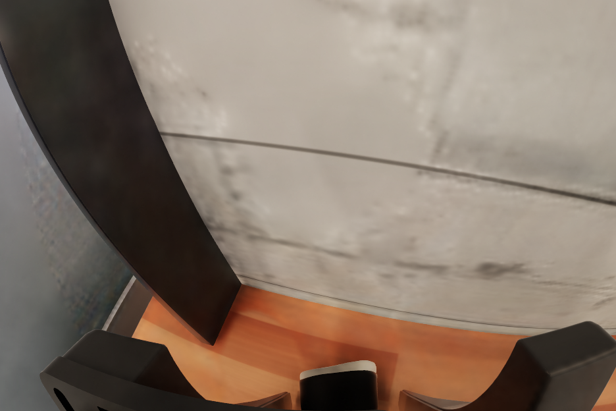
**Question:** Given the gripper's current pointing direction, how far ahead of the fingertips is point <208, 194>, in mm?
**Answer:** 10 mm

**Question:** Compared with the jaws, is point <208, 194> on the left or the right?
**Answer:** Left

**Question:** Of point <341, 276> and point <297, 240>, which do my fingertips lie closer to?
**Answer:** Point <341, 276>

